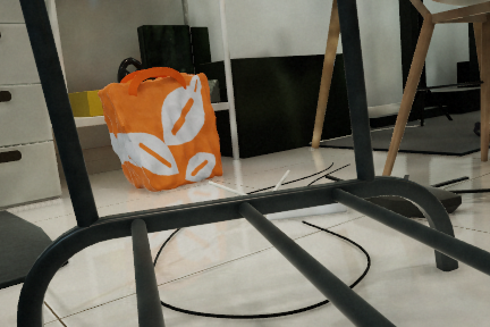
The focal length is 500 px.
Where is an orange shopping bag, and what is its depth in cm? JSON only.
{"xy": [163, 115], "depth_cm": 146.2}
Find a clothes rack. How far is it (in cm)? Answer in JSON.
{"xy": [348, 196], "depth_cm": 56.3}
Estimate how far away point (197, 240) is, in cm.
90.7
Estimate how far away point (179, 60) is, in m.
1.91
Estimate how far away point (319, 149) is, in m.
1.95
